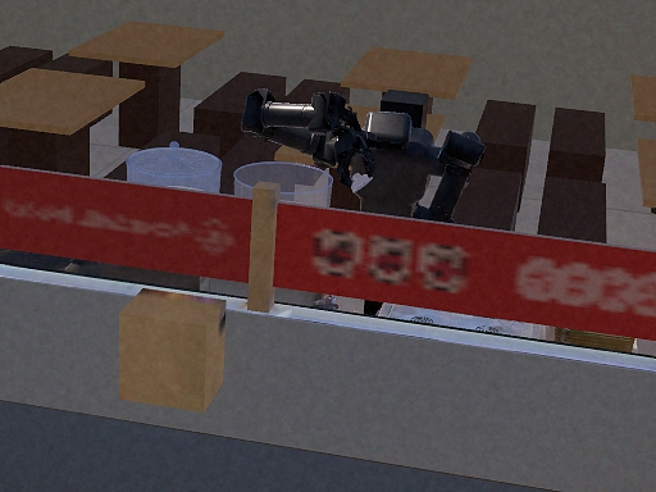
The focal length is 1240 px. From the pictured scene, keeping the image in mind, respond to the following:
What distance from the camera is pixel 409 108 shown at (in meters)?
4.304

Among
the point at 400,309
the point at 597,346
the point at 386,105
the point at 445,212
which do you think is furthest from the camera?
the point at 386,105

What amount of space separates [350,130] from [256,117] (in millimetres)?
365

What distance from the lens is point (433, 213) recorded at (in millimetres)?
3811

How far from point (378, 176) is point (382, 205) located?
11.6 centimetres

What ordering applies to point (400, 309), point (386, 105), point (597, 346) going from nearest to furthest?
point (597, 346)
point (400, 309)
point (386, 105)

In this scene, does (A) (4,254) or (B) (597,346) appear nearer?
(B) (597,346)

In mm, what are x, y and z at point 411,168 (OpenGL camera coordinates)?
(280, 259, -4145)

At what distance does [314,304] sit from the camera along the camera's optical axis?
3637 millimetres

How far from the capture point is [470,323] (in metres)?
3.982

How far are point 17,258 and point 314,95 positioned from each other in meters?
1.124

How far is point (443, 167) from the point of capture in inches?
163.11

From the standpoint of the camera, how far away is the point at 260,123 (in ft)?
13.290

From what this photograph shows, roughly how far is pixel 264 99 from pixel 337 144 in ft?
1.048

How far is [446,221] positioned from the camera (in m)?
3.814

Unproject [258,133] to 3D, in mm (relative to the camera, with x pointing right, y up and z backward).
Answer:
(-228, 366, -4061)

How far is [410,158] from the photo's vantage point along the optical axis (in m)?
4.131

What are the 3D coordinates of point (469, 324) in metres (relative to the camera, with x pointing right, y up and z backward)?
(0.453, -0.252, -3.972)

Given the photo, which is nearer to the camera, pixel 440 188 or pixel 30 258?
pixel 440 188

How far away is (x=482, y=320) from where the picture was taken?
4008 mm

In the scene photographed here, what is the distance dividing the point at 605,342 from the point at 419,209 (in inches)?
27.86

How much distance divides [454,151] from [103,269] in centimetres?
114.0
